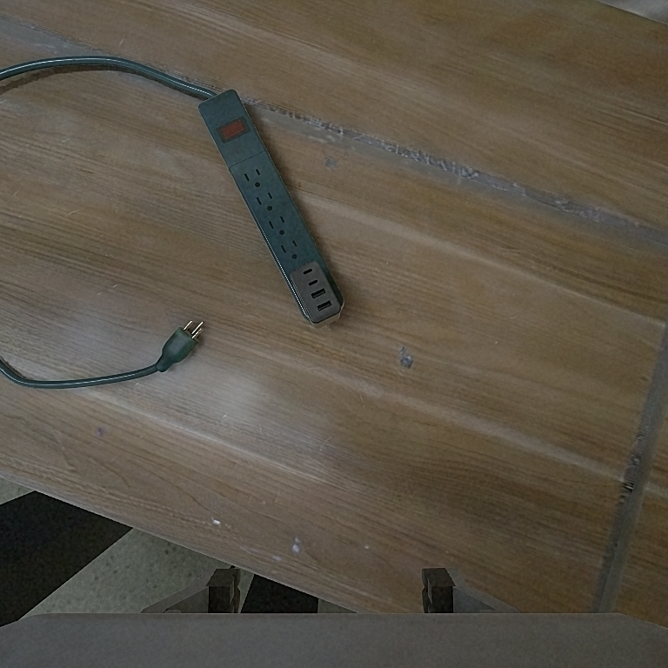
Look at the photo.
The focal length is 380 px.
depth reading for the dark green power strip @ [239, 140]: 0.40m.
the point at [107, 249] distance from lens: 0.42m.
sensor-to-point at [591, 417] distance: 0.41m.
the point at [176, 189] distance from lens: 0.43m.
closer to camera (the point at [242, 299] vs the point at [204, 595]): The point at [204, 595].
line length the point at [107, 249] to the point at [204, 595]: 0.39m.
